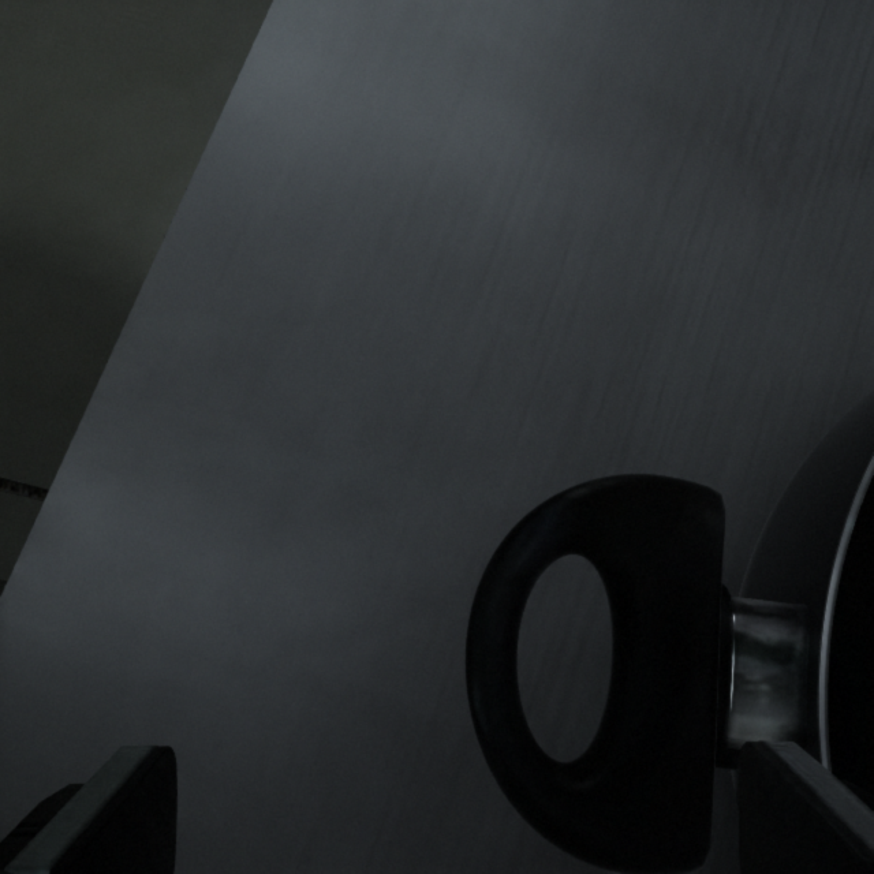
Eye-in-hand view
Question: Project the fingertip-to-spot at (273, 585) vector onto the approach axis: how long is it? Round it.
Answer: I'd say 0.16 meters.

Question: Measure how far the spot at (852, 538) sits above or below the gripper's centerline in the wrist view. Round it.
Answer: Approximately 0.01 meters up.

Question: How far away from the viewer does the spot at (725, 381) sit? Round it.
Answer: The camera is 0.31 meters from the spot at (725, 381).

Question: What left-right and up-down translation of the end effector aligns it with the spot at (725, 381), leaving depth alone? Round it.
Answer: Jog 0.09 meters to the right and 0.06 meters up.

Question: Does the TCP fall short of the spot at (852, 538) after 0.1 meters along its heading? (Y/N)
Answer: Y

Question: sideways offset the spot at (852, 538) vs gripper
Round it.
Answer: Best guess: 0.13 meters to the right.

